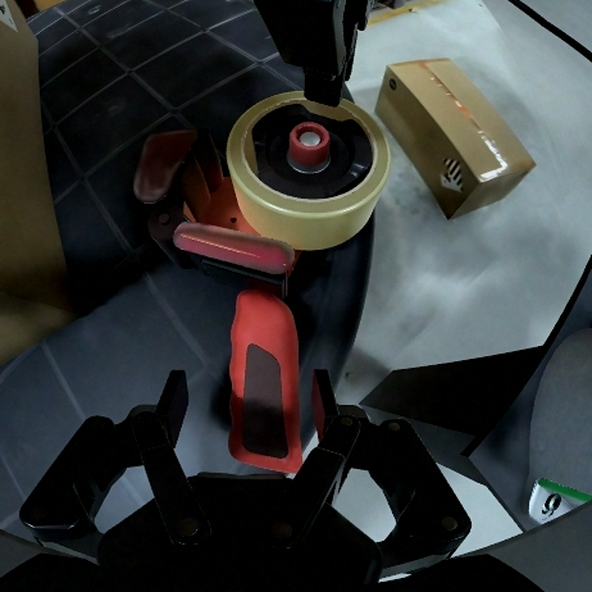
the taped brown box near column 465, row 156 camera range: 82.2 centimetres
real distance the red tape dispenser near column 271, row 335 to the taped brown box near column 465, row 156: 90.8 centimetres
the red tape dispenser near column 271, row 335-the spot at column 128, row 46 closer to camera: The red tape dispenser near column 271, row 335
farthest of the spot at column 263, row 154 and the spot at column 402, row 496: The spot at column 263, row 154
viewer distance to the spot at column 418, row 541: 7.7 centimetres
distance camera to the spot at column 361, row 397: 87.9 centimetres
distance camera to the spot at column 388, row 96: 98.9 centimetres
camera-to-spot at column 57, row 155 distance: 25.4 centimetres
